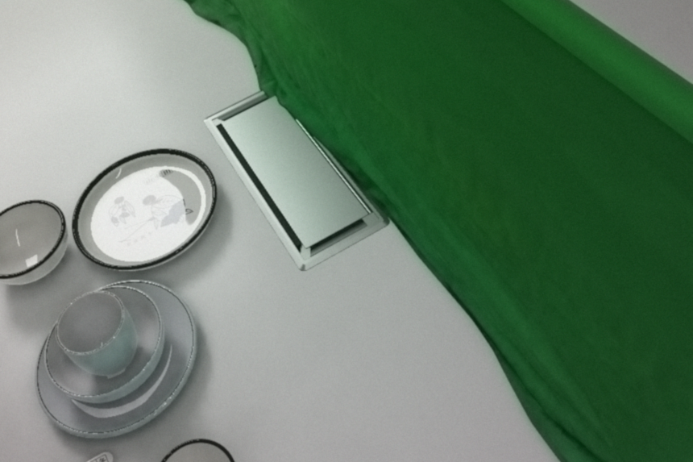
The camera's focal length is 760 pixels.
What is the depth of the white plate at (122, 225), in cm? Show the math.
True span ≈ 18.7 cm
Opposite edges: (75, 244), (213, 175)
Span in the image = √((213 - 75)² + (244 - 175)²) = 154 px
Distance = focal length · true span / span in the image = 760 · 18.7 / 154 = 92.3 cm
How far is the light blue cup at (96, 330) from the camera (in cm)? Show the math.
True span ≈ 8.9 cm
Opposite edges: (69, 303), (129, 363)
Span in the image = √((129 - 69)² + (363 - 303)²) = 85 px
Distance = focal length · true span / span in the image = 760 · 8.9 / 85 = 79.6 cm
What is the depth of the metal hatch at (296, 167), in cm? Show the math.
True span ≈ 9.9 cm
Opposite edges: (259, 192), (322, 150)
Span in the image = √((322 - 259)² + (192 - 150)²) = 76 px
Distance = focal length · true span / span in the image = 760 · 9.9 / 76 = 99.0 cm
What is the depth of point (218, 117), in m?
1.06
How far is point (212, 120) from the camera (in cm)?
106.2
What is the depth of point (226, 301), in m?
0.86
